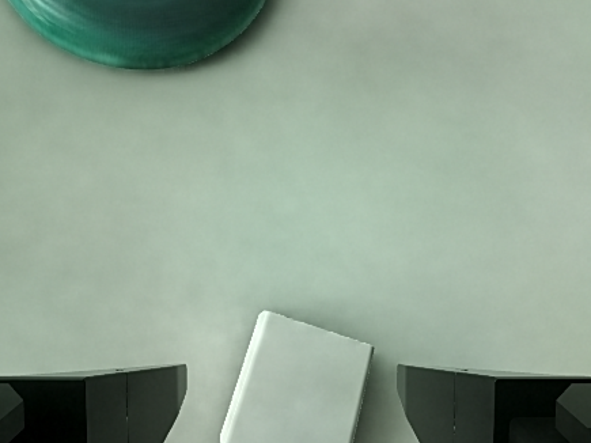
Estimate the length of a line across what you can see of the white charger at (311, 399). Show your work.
Physical span ≈ 5.8 cm
Edge pixels: (239, 376), (358, 414)
Apparent span = √((358 - 239)² + (414 - 376)²) = 125 px
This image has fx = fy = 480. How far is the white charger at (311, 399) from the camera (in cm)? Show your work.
Distance from the camera = focal length × physical span / apparent span = 480 × 5.8 / 125 = 22.3 cm
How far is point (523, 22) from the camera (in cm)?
35.2
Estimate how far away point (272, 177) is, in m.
0.280
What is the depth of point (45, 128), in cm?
26.6
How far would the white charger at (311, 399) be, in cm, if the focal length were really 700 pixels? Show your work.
Distance from the camera = focal length × physical span / apparent span = 700 × 5.8 / 125 = 32.5 cm
